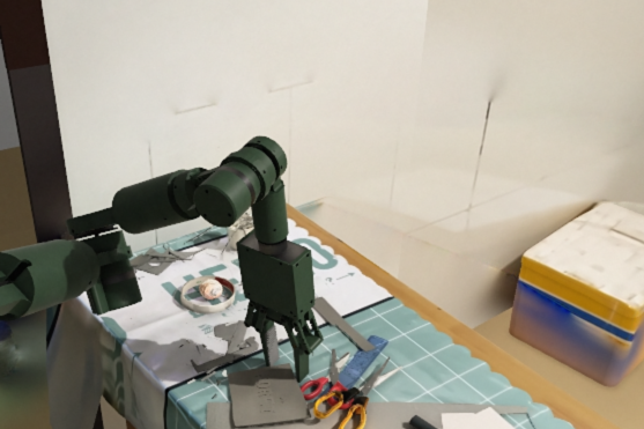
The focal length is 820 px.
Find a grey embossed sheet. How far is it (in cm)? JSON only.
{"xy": [260, 404], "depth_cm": 112.6}
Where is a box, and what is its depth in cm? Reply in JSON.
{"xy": [571, 341], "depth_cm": 252.9}
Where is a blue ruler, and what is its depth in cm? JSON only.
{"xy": [354, 369], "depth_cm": 121.4}
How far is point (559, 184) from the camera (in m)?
2.65
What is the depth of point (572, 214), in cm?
281.5
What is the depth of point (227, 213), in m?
0.90
